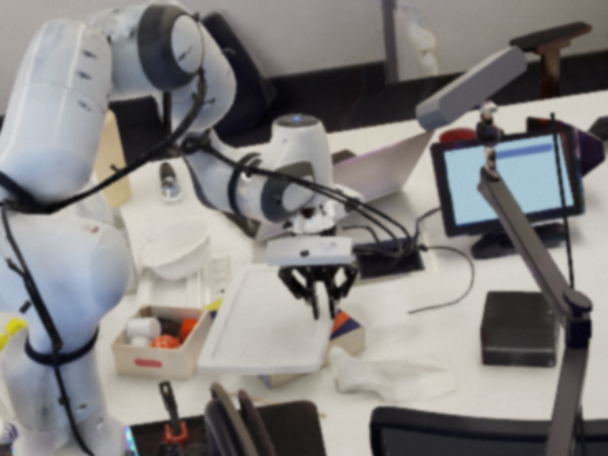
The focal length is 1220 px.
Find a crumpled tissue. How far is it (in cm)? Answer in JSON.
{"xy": [367, 375], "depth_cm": 192.4}
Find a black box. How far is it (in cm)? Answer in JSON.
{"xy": [504, 322], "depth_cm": 193.7}
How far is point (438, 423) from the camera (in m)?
1.42
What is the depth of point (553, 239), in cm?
223.8
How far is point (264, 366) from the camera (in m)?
1.92
